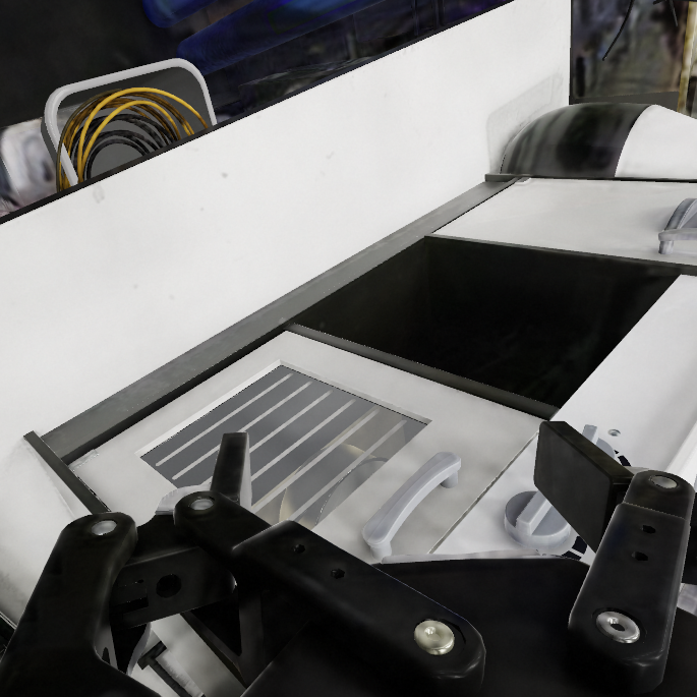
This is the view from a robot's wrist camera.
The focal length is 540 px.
Input: Which sits closer to the camera, the coiled cable at (111, 97) or the blue cylinder at (305, 1), in this frame?
A: the coiled cable
B: the blue cylinder
Output: A
Input: Checking: how far is the point at (41, 250) from my camera right now?
A: 0.514 m
B: 0.295 m
Output: A
Input: When you look at this photo, can you tell me which of the two, the point at (241, 514) or the point at (250, 59), is positioned farther away from the camera that took it?
A: the point at (250, 59)
B: the point at (241, 514)
Output: A
Input: Quick one: depth of the point at (530, 498)?
A: 2.249 m
B: 1.223 m
C: 0.362 m
D: 0.665 m
Output: C
